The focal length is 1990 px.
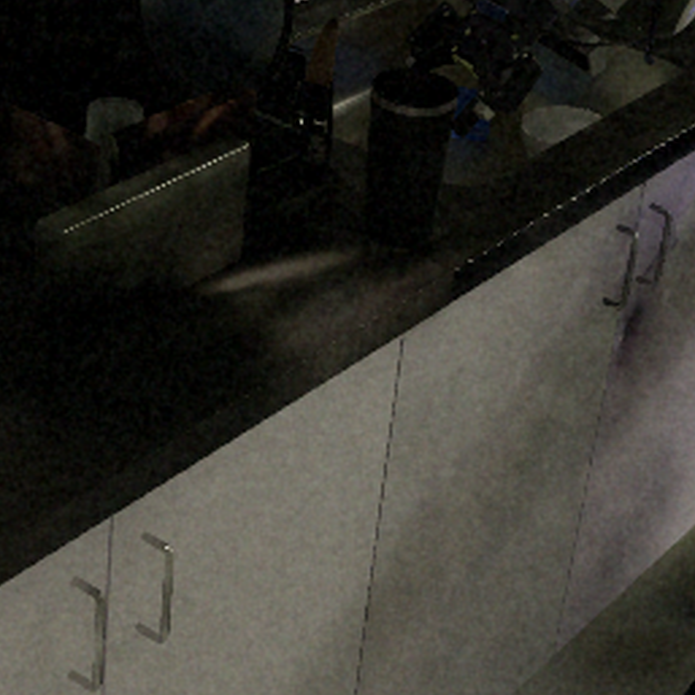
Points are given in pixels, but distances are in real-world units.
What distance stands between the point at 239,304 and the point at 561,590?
2.937 feet

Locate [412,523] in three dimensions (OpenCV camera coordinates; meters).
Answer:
(0.070, 0.189, 2.147)

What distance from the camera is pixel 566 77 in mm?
2624

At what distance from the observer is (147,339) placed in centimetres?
180.8

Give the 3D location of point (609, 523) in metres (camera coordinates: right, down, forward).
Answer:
(0.351, 0.235, 2.656)

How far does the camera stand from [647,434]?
2.643 m

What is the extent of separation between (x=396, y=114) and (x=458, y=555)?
59.4cm

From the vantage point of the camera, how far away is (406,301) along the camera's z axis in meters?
1.919

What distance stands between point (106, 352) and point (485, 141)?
935mm

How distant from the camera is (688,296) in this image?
8.420ft

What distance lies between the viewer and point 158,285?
184.8 cm

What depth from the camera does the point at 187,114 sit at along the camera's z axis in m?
1.919

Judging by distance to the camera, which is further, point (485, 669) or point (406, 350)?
point (485, 669)

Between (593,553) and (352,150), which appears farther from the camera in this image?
(593,553)

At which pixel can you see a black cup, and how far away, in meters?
(404, 155), 1.940 meters

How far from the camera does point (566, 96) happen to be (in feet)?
8.639

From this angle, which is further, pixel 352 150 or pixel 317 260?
pixel 352 150

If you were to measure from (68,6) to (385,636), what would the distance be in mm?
780

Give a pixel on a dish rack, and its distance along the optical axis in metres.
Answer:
(25, 163), 1.891 metres

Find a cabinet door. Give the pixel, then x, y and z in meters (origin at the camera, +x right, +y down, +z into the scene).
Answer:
(488,493), at (0.161, 0.167, 2.283)
